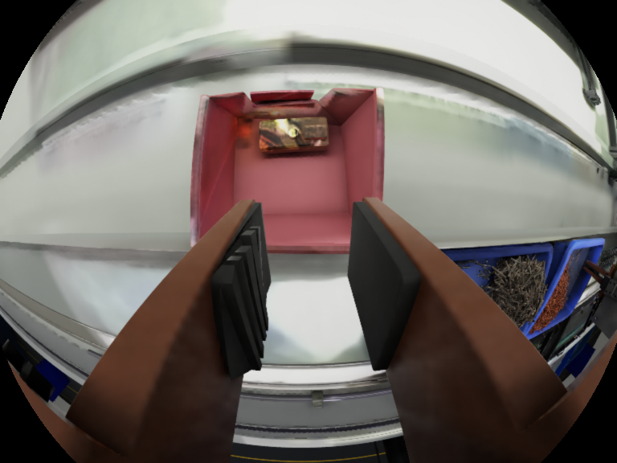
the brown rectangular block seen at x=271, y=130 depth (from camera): 0.180 metres
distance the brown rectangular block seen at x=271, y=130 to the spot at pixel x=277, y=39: 0.153 metres
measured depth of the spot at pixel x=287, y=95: 0.173 metres
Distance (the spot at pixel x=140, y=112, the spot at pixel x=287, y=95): 0.282 metres
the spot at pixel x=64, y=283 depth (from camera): 0.209 metres
